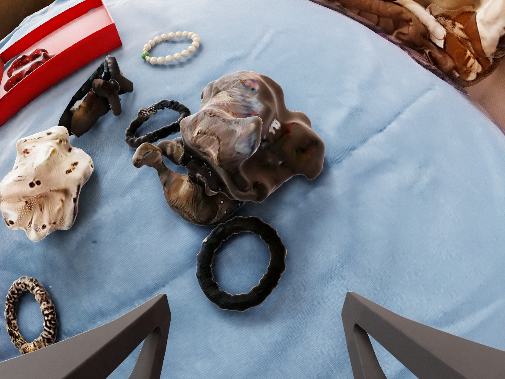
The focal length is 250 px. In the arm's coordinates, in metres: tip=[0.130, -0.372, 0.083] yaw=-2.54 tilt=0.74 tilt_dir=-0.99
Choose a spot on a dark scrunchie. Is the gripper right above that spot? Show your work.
Dark scrunchie: at (264, 155)
Where the gripper would land: (253, 306)
Error right in the image ≈ 0.005 m
Error up in the image ≈ 0.084 m
Image right, in the arm's axes = (cos(yaw), sin(yaw)) = (cos(-2.54), sin(-2.54)) = (-0.824, -0.566)
Image up, in the arm's axes = (-sin(yaw), cos(yaw)) = (0.566, -0.824)
Move = error right × image right + error up × image up = 0.005 × (-0.824, -0.566) + 0.084 × (0.566, -0.824) = (0.043, -0.072) m
New position = tip + move = (0.130, -0.372) + (0.043, -0.072) = (0.173, -0.444) m
Distance to move = √(0.043² + (-0.072)²) = 0.084 m
Lined up (within 0.02 m)? 0.084 ≥ 0.02, so no
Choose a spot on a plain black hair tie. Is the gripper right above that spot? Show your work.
Plain black hair tie: at (203, 269)
Where the gripper would land: (253, 306)
Error right in the image ≈ -0.031 m
Error up in the image ≈ 0.022 m
Image right, in the arm's axes = (cos(yaw), sin(yaw)) = (cos(-2.54), sin(-2.54)) = (-0.824, -0.566)
Image up, in the arm's axes = (-sin(yaw), cos(yaw)) = (0.566, -0.824)
Move = error right × image right + error up × image up = -0.031 × (-0.824, -0.566) + 0.022 × (0.566, -0.824) = (0.038, -0.001) m
New position = tip + move = (0.130, -0.372) + (0.038, -0.001) = (0.168, -0.373) m
Distance to move = √(0.038² + (-0.001)²) = 0.038 m
Lined up (within 0.02 m)? 0.038 ≥ 0.02, so no
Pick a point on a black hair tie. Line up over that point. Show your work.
Black hair tie: at (142, 117)
Where the gripper would land: (253, 306)
Error right in the image ≈ -0.095 m
Error up in the image ≈ 0.149 m
Image right, in the arm's axes = (cos(yaw), sin(yaw)) = (cos(-2.54), sin(-2.54)) = (-0.824, -0.566)
Image up, in the arm's axes = (-sin(yaw), cos(yaw)) = (0.566, -0.824)
Move = error right × image right + error up × image up = -0.095 × (-0.824, -0.566) + 0.149 × (0.566, -0.824) = (0.163, -0.069) m
New position = tip + move = (0.130, -0.372) + (0.163, -0.069) = (0.293, -0.441) m
Distance to move = √(0.163² + (-0.069)²) = 0.177 m
Lined up before the move (within 0.02 m)? 0.177 ≥ 0.02, so no
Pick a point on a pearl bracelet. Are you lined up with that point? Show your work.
Pearl bracelet: at (185, 53)
Where the gripper would land: (253, 306)
Error right in the image ≈ -0.071 m
Error up in the image ≈ 0.248 m
Image right, in the arm's axes = (cos(yaw), sin(yaw)) = (cos(-2.54), sin(-2.54)) = (-0.824, -0.566)
Image up, in the arm's axes = (-sin(yaw), cos(yaw)) = (0.566, -0.824)
Move = error right × image right + error up × image up = -0.071 × (-0.824, -0.566) + 0.248 × (0.566, -0.824) = (0.199, -0.164) m
New position = tip + move = (0.130, -0.372) + (0.199, -0.164) = (0.329, -0.536) m
Distance to move = √(0.199² + (-0.164)²) = 0.258 m
Lined up (within 0.02 m)? 0.258 ≥ 0.02, so no
